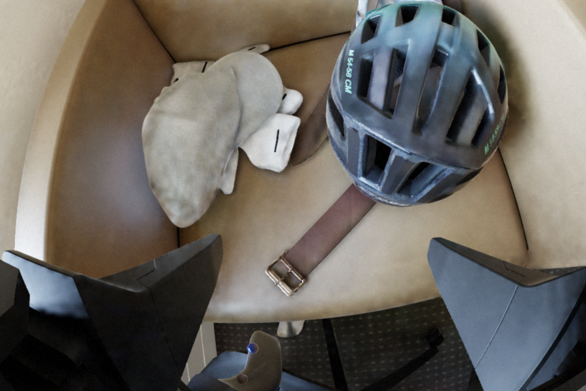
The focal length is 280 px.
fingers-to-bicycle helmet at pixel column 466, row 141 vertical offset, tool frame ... up: 3 centimetres
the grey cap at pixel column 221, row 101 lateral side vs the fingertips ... left
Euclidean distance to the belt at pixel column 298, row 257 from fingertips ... 26 centimetres
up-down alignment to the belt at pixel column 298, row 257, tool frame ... down: 14 centimetres
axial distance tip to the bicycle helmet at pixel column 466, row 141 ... 13 centimetres
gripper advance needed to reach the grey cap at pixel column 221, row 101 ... 30 centimetres
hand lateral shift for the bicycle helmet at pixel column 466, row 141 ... right: 14 centimetres
